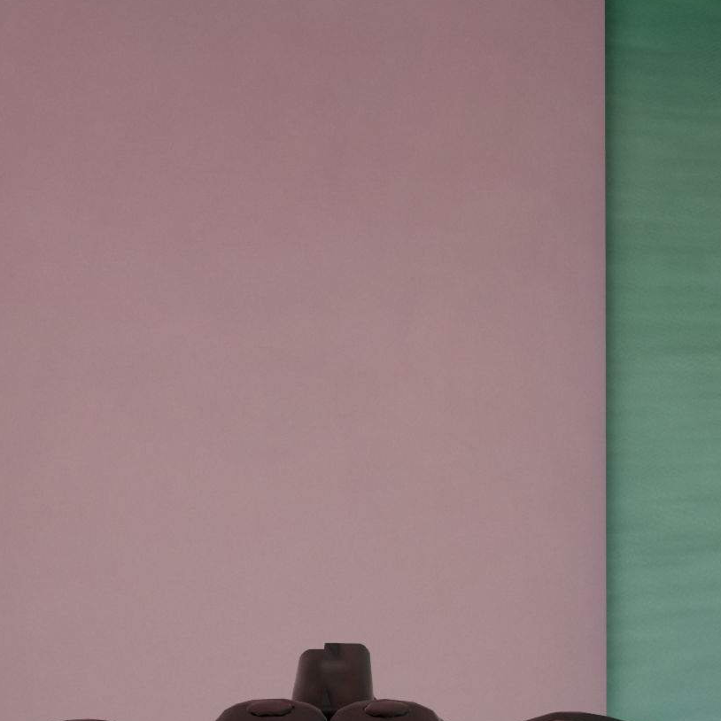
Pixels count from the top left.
is the camera less than 190 millimeters away from the spot at pixel (523,589)
Return a boolean.

false

What's the range from the camera to the spot at pixel (340,253)? Use a full sentence.

The spot at pixel (340,253) is at a depth of 431 millimeters.

Depth to the spot at pixel (445,605), please. Use a full sentence.

From the viewpoint of this photo, the spot at pixel (445,605) is 441 millimeters away.

quick q: the spot at pixel (385,453) under 900 millimeters from the cam? Return a boolean.

true

What's the 3D distance the spot at pixel (523,589) to the spot at pixel (385,453)? Use a full sentence.

The distance from the spot at pixel (523,589) to the spot at pixel (385,453) is 87 millimeters.

depth from camera for the spot at pixel (34,87)
Use a full sentence.

The distance between the lens and the spot at pixel (34,87) is 391 millimeters.

How far off is the spot at pixel (546,481) from whoever took this picture? Use a full sentence.

The distance from the camera to the spot at pixel (546,481) comes out to 460 millimeters.

From where this photo was taken, how far away is the spot at pixel (274,391)? Use a full sentence.

Along the camera's viewing axis, the spot at pixel (274,391) is 419 millimeters out.

